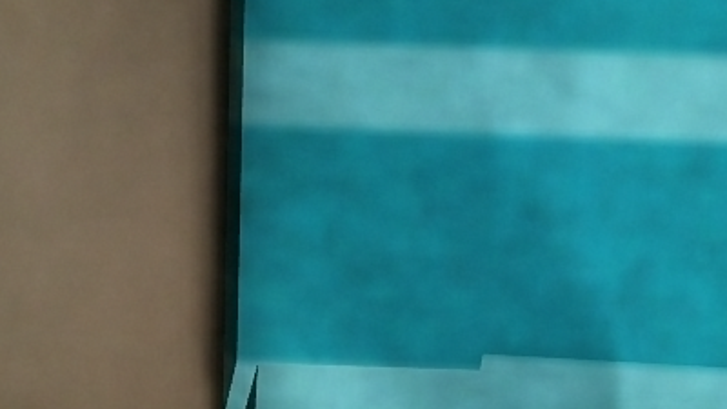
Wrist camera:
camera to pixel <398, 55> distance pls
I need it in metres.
0.108

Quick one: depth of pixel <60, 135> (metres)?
0.114

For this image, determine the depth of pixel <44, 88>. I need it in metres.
0.113

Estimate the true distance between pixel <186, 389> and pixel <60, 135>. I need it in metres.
0.024

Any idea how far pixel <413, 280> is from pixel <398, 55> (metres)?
0.018

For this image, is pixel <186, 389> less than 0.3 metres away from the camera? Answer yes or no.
yes

